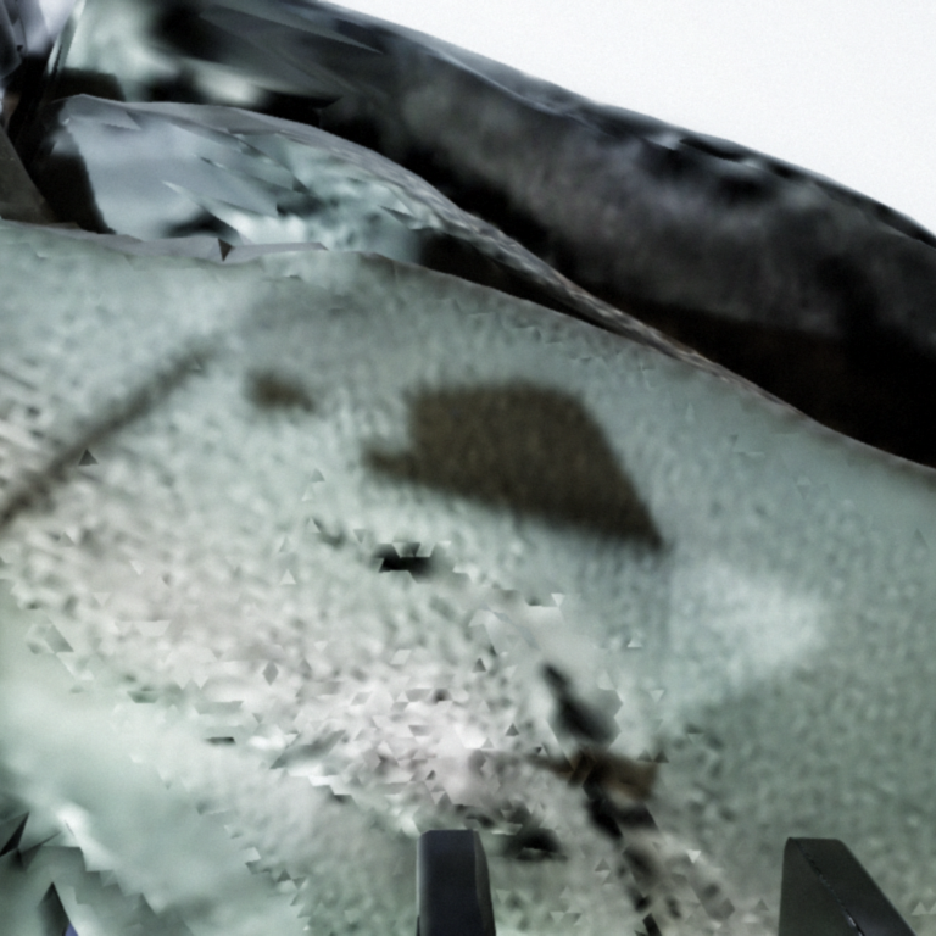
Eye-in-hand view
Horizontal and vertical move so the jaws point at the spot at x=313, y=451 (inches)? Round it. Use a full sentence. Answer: Relative to where the gripper currently aims, the spot at x=313, y=451 lies 2 inches left and 2 inches up.
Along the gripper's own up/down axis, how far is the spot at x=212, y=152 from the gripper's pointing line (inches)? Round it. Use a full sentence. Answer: To line the gripper up with the spot at x=212, y=152 in its own frame, it must move 4 inches up.
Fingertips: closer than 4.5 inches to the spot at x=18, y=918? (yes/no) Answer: yes
